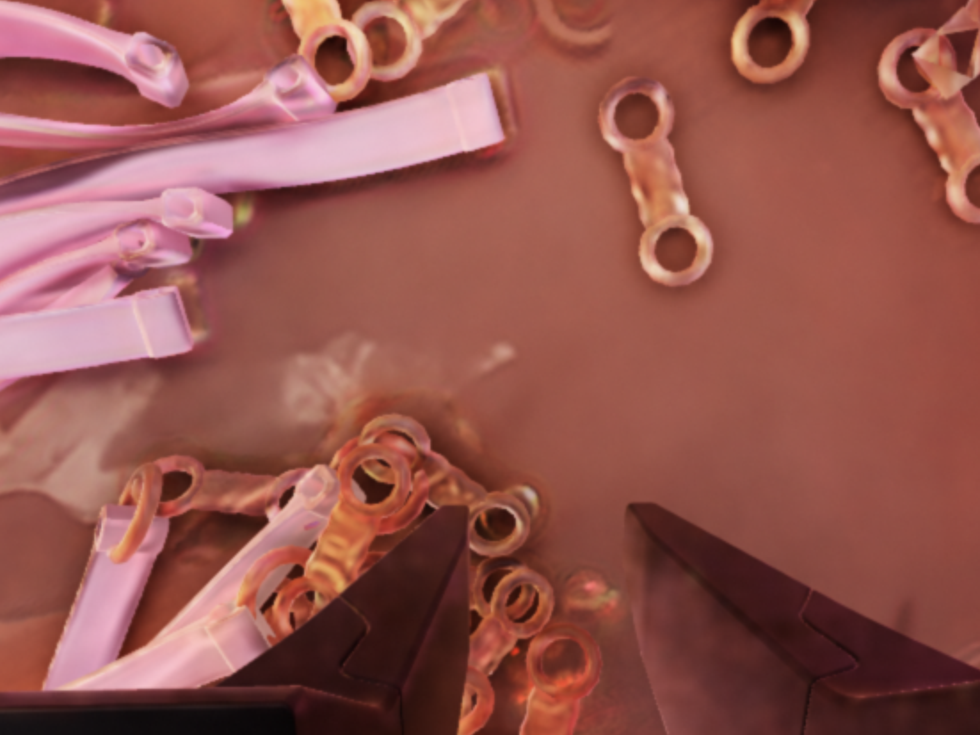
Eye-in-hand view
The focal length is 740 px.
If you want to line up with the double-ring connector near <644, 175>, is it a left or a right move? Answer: right
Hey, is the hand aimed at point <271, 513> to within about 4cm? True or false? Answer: False.
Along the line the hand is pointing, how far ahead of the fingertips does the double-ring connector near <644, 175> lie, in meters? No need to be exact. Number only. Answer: 0.12
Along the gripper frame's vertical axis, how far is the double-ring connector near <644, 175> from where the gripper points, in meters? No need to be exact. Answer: 0.05 up
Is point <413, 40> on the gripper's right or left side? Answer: left
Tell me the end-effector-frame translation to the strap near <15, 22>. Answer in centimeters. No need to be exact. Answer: 12 to the left, 8 up, 11 forward
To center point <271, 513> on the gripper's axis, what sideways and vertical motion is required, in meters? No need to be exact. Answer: 0.07 to the left, 0.04 down
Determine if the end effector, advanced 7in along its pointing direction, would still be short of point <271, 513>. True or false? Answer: False.
